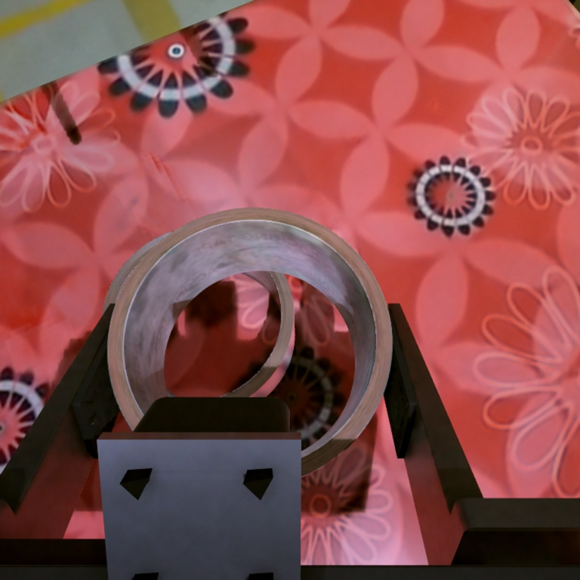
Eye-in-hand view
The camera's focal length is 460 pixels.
<question>Is the camera closer to the point at 349,236 than to the beige tape roll @ 131,360?</question>
<answer>no</answer>
<question>Is the camera closer to the point at 33,82 than to the point at 461,1?</question>
<answer>no</answer>
<question>Is the camera closer to the point at 290,553 than to the point at 223,268?</question>
<answer>yes</answer>
<question>Is the camera closer to the point at 559,176 than to the point at 421,504?</question>
<answer>no</answer>
<question>Length of the straight line joining the point at 349,236 and the beige tape roll @ 131,360? A rough figure will do. Answer in a sentence.</question>
<answer>The real-world distance between the point at 349,236 and the beige tape roll @ 131,360 is approximately 6in.</answer>
